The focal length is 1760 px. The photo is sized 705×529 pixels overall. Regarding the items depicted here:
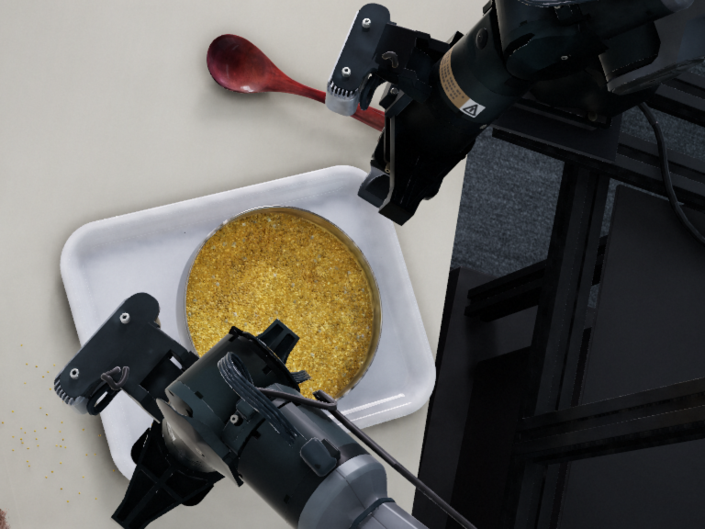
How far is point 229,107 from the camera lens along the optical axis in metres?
1.331

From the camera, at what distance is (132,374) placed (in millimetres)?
1062

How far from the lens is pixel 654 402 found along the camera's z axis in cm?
118.9

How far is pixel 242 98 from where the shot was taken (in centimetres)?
133.6

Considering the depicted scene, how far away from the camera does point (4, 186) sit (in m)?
1.255

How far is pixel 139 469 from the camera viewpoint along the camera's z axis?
109.7cm

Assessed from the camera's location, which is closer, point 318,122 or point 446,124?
point 446,124

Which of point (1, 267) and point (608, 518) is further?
point (608, 518)

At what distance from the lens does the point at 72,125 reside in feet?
4.208

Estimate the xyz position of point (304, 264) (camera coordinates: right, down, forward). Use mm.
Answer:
(-35, 0, 1262)

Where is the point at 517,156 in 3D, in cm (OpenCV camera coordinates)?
(21.4, -14.0, 228.2)

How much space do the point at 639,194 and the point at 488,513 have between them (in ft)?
1.520

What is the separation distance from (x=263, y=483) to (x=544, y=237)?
1.387 m

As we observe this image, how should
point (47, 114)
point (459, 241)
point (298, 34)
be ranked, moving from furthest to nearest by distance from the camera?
point (459, 241) → point (298, 34) → point (47, 114)

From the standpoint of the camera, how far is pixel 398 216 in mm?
1217

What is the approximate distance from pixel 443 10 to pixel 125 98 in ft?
0.916

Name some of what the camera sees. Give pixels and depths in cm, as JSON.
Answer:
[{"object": "yellow millet", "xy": [218, 277], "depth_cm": 123.6}]

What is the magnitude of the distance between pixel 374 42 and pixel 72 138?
9.41 inches
